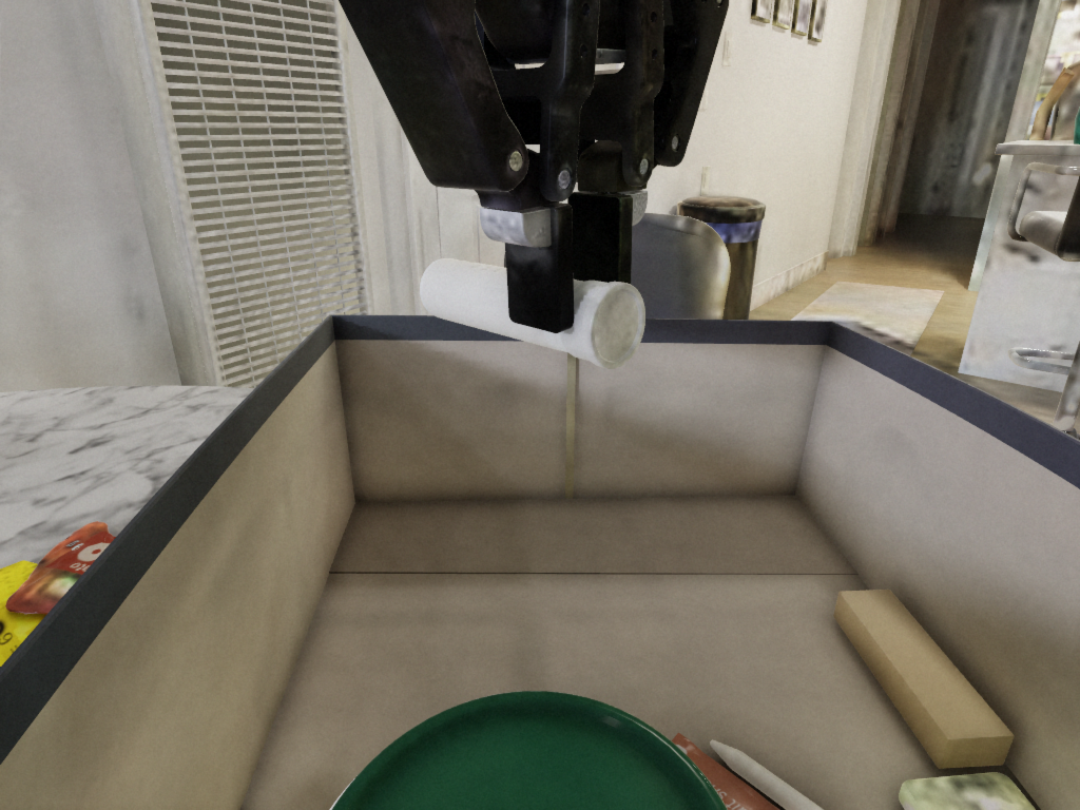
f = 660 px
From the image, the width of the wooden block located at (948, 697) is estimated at 2.9 cm.
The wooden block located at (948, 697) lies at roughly 24.0 cm from the camera.
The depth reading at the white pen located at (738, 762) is 22.5 cm.
